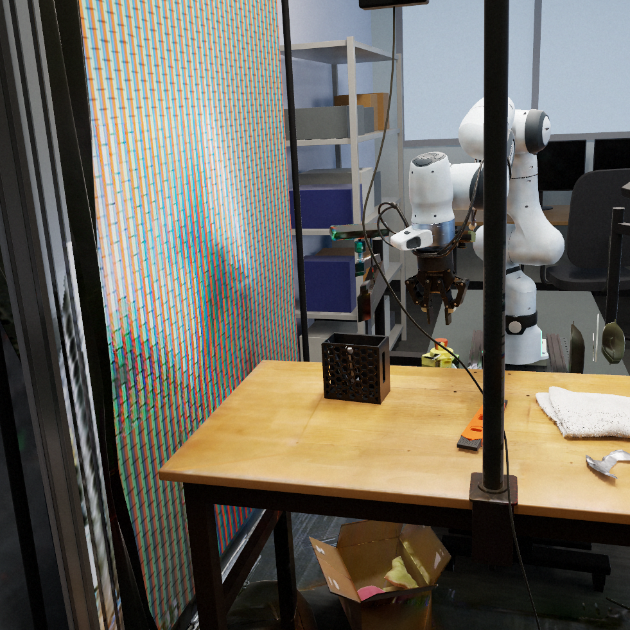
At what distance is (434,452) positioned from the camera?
1.301 m

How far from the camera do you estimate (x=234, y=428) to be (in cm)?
144.9

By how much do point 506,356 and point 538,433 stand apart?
628mm

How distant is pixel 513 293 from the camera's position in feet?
6.269

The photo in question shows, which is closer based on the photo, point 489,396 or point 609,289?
point 489,396

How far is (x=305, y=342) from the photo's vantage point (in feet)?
9.728

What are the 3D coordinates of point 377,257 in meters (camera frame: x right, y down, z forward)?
(0.198, -0.180, 2.164)

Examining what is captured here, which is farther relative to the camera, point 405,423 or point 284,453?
point 405,423

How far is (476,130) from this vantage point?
60.98 inches

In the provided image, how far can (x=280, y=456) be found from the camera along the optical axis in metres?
1.319

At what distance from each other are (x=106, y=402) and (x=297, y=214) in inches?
62.66

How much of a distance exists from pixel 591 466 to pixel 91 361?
92.1 centimetres

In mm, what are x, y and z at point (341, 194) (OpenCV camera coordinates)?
(124, -570, 3244)

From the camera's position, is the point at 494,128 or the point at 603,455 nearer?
the point at 494,128

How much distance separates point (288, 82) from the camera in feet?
8.743

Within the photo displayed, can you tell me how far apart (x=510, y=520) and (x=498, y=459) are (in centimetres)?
9.7

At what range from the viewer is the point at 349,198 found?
323.8 cm
